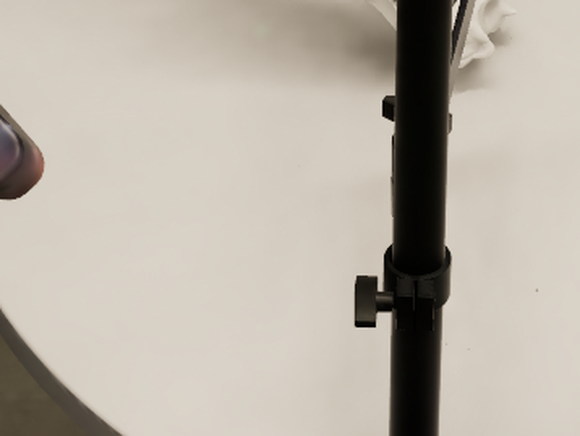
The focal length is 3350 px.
distance between the black pole at (420, 219) and point (514, 357) ... 1 ft.
point-to-point distance point (511, 200)–point (396, 423) ... 1 ft.
spatial distance point (564, 109) to point (200, 286) ... 1 ft.
more remote of the black pole at (420, 219) and point (564, 109) ... Point (564, 109).
distance from camera to point (514, 357) ... 6 ft.
depth reading for point (396, 423) ... 6 ft.
sensor-to-point (200, 286) distance ... 7 ft.
point-to-point distance point (130, 78)–point (574, 94) ... 1 ft.
